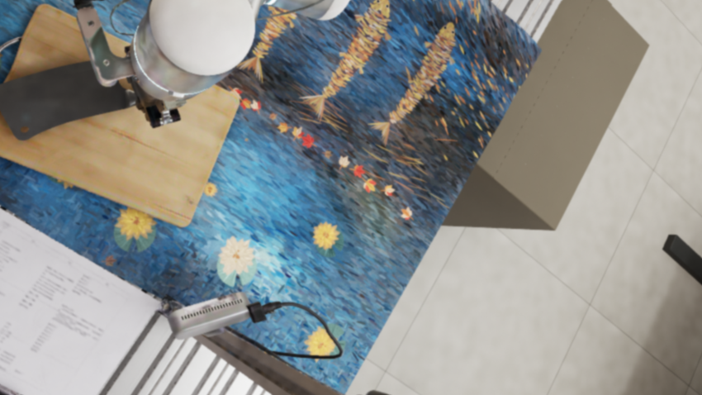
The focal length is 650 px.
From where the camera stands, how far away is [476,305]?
7.200 feet

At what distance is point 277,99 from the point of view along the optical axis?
112.4 cm

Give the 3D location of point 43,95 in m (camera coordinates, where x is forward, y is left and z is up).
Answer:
(0.929, 0.444, 0.147)

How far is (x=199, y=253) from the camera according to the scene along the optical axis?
3.491ft

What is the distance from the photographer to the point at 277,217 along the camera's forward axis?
3.679 feet

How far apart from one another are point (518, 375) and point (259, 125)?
60.66 inches

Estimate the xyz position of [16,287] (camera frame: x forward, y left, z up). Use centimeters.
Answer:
(95.0, 48.8, -13.1)

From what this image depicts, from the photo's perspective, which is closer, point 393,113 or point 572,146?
point 393,113

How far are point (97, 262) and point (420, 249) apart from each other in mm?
572

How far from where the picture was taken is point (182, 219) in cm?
103.7

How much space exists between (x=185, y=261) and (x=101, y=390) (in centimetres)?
22.7

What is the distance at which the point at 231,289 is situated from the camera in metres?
1.086

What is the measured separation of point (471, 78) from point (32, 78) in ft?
2.598

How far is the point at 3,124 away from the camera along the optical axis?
931mm

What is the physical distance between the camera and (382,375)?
2.044 metres

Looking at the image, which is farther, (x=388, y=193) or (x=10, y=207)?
(x=388, y=193)

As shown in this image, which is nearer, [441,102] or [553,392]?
[441,102]
